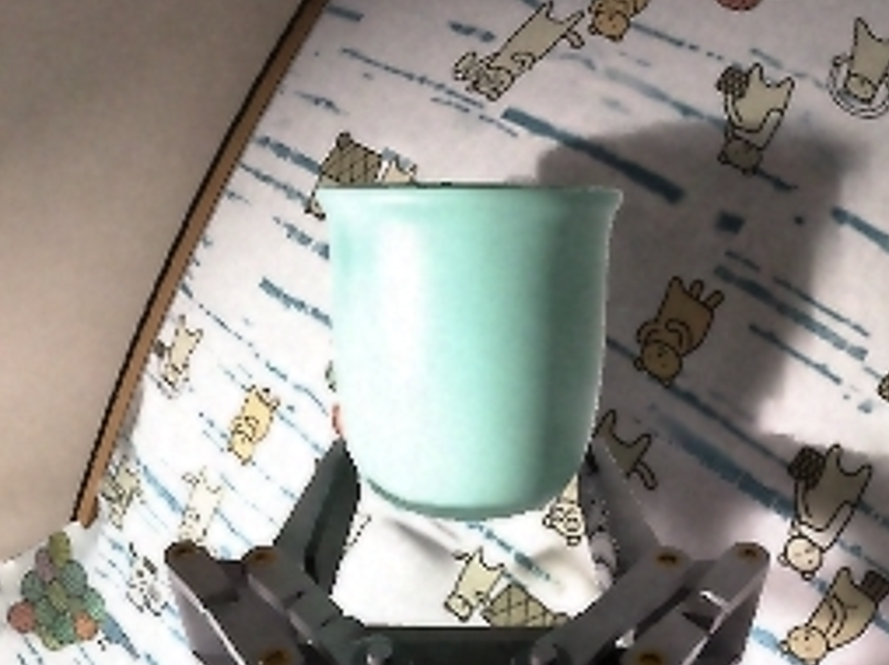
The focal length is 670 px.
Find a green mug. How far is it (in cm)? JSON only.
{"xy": [491, 439], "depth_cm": 16.4}
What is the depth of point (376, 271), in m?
0.160
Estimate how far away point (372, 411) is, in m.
0.171
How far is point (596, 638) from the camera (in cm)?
11.5
